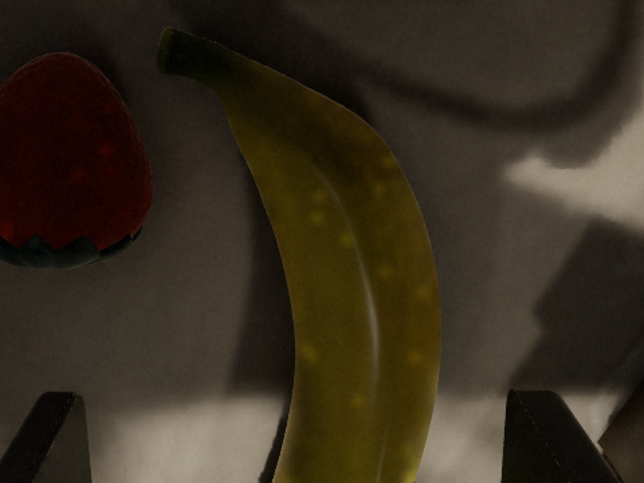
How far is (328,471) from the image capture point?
0.660ft

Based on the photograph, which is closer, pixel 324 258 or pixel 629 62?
pixel 324 258

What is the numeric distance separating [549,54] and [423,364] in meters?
0.082

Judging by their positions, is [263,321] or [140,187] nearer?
[140,187]

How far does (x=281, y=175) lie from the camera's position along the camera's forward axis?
0.609ft

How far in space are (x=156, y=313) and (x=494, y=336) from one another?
92 millimetres

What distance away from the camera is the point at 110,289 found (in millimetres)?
225

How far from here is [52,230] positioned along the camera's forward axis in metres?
0.179

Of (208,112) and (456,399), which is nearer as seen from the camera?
(208,112)

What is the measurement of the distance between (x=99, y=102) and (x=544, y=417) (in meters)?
0.117

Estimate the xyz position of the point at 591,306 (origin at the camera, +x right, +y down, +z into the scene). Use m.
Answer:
(0.072, 0.017, 0.230)

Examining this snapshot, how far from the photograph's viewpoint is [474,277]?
0.226m

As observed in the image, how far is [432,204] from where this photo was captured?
0.724ft

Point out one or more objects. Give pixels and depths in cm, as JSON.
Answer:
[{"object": "red strawberry", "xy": [85, 158], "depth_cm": 17.9}, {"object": "yellow banana", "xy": [357, 222], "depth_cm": 18.6}]

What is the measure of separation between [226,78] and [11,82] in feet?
0.154

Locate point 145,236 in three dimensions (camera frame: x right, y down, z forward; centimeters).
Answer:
(-4.6, -0.1, 22.1)

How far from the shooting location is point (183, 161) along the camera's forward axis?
21.6 centimetres

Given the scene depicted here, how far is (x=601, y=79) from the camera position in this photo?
0.699 feet
